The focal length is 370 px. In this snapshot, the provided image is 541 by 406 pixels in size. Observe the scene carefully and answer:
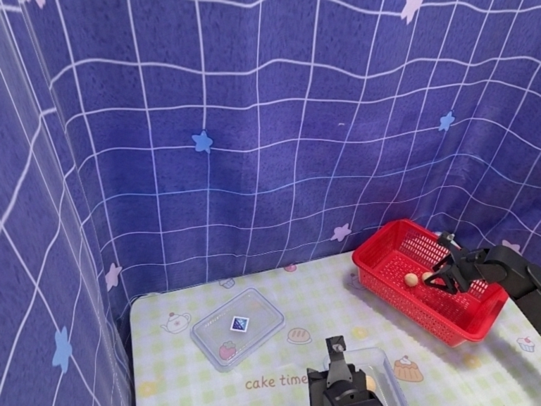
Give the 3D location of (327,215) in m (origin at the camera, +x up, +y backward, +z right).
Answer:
(-0.033, -0.990, 0.151)

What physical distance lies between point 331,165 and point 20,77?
64.4 cm

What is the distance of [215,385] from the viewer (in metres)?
0.81

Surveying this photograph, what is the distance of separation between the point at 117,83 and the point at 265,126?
276 mm

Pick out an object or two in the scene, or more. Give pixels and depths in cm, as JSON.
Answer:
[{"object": "clear lid", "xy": [227, 328], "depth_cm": 89.5}, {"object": "red plastic basket", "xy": [371, 262], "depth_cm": 107.1}]

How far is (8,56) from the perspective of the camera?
336 millimetres

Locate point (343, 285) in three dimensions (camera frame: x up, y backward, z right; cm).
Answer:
(-23.1, -104.5, 20.5)

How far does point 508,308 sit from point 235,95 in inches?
36.75

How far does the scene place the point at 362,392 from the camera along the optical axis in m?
0.59

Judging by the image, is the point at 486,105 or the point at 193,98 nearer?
the point at 193,98

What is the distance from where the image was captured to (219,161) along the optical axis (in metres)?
0.75

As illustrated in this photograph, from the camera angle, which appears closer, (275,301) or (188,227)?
(188,227)

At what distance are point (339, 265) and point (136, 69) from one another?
768mm

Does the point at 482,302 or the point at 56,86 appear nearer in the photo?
the point at 56,86

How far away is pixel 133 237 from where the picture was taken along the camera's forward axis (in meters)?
0.85

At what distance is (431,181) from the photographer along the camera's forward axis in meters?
1.06

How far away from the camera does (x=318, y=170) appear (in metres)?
0.88

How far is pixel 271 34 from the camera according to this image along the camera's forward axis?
2.120ft
